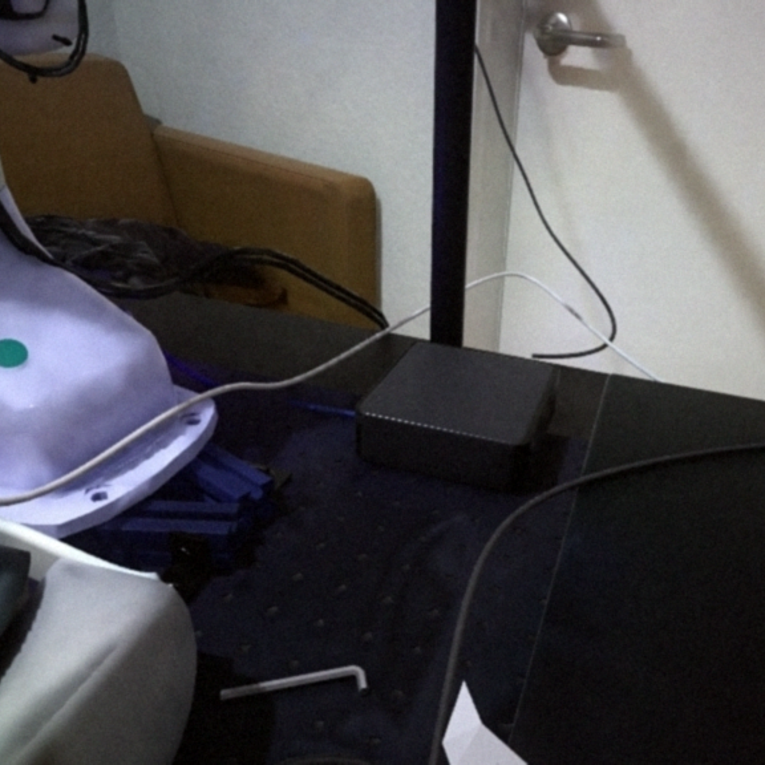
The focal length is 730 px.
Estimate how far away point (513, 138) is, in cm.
127.8
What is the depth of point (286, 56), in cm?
139.4
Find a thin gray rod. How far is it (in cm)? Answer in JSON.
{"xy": [230, 695], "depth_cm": 31.3}
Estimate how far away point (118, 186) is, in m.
1.525
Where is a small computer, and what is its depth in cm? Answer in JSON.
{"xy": [478, 426], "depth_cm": 45.3}
